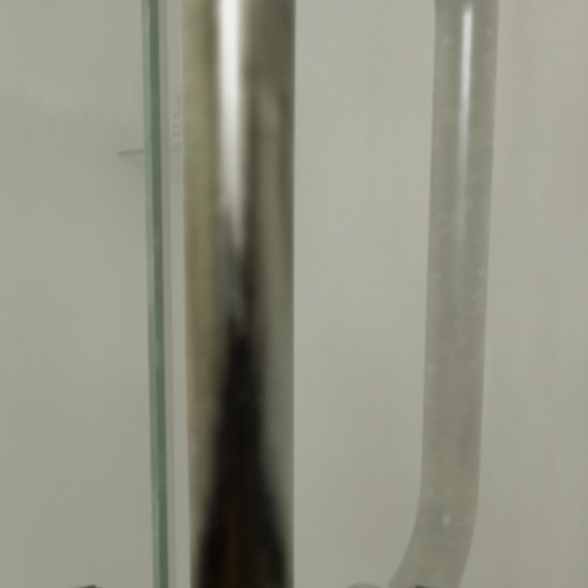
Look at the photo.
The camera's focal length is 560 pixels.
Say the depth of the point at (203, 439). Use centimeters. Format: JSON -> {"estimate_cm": 8.9}
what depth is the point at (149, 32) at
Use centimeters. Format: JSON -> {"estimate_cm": 17.4}
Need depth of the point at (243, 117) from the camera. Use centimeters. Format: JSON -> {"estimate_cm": 8.4}
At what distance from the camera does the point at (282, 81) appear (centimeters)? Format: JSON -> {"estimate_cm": 8.7}
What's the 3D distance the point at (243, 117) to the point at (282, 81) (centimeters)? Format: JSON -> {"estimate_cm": 0.9}
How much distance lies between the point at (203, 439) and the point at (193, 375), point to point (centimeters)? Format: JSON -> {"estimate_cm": 1.0}
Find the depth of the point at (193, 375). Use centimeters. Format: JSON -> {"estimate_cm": 9.0}
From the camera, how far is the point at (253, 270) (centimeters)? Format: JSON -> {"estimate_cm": 8.6}
